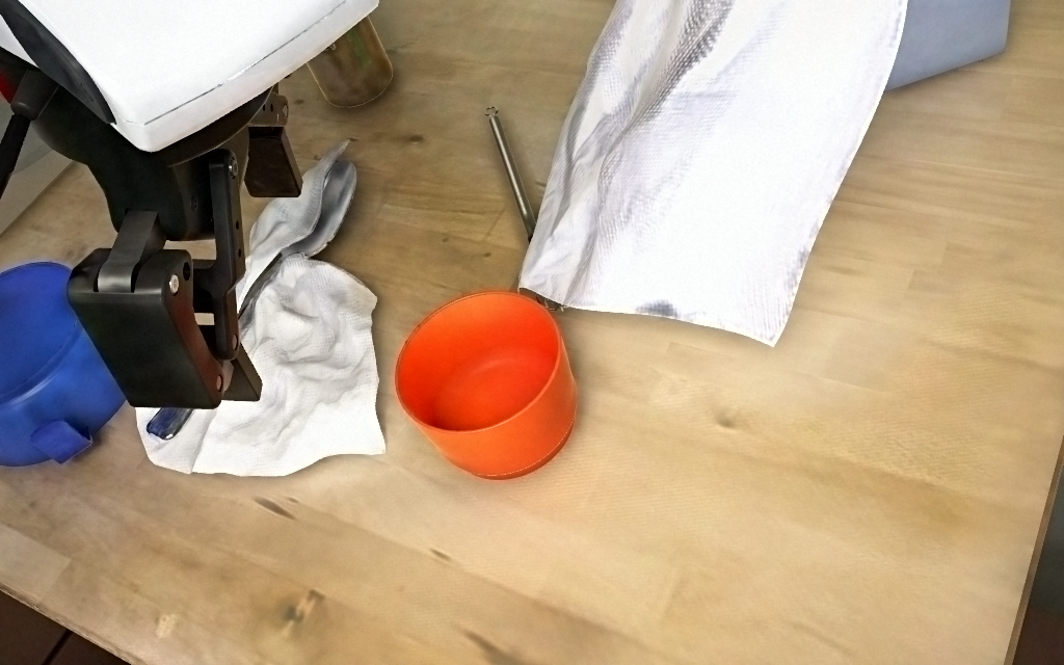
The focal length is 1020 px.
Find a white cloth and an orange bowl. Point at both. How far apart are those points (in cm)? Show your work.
White cloth: at (705, 102), depth ≈ 40.0 cm
Orange bowl: at (456, 378), depth ≈ 47.8 cm
Gap across the image ≈ 15.2 cm
Depth gap = 47.8 − 40.0 = 7.8 cm
Distance = √(gap across the image² + depth gap²) = √(15.2² + 7.8²) = 17.1 cm
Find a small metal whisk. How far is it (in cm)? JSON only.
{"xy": [500, 133], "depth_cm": 58.1}
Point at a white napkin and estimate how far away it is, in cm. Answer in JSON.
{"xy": [325, 309], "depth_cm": 52.9}
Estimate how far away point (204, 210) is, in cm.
30.8
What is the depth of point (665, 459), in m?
0.43
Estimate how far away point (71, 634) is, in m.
1.57
